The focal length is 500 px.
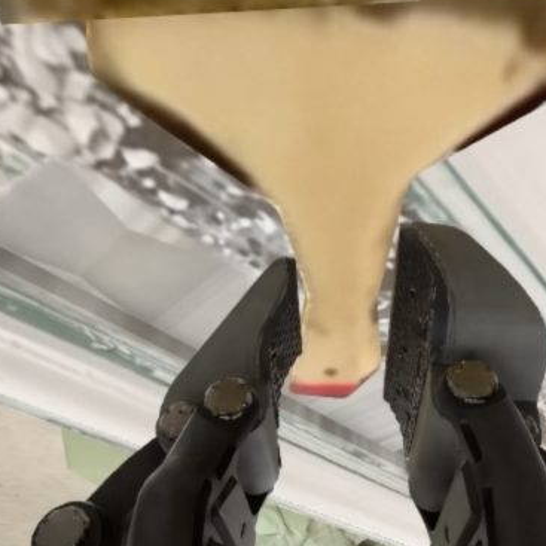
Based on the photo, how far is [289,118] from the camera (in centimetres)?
9.0

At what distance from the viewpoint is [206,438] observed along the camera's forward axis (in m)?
0.08

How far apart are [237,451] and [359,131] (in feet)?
0.19

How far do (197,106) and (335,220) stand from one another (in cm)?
3.4

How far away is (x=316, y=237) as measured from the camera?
0.354ft

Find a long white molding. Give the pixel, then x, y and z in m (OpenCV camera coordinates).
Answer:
(46, 329), at (-0.112, 0.030, 0.262)

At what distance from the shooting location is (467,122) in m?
0.09

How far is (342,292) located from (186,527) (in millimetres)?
69

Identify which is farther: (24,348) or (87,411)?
(87,411)

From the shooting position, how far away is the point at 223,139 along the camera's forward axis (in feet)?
0.31

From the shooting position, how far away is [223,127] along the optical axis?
9.3 centimetres

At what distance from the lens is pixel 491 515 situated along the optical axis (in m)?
0.06

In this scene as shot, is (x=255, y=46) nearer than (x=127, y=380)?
Yes

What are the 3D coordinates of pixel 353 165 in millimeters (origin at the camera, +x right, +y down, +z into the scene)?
(15, -20, 95)

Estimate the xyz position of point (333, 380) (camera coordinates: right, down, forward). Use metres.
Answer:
(0.019, 0.033, 0.150)

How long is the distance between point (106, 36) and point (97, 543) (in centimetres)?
7.8

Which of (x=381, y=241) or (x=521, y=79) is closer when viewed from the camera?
(x=521, y=79)

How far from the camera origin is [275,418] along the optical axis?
0.342 feet
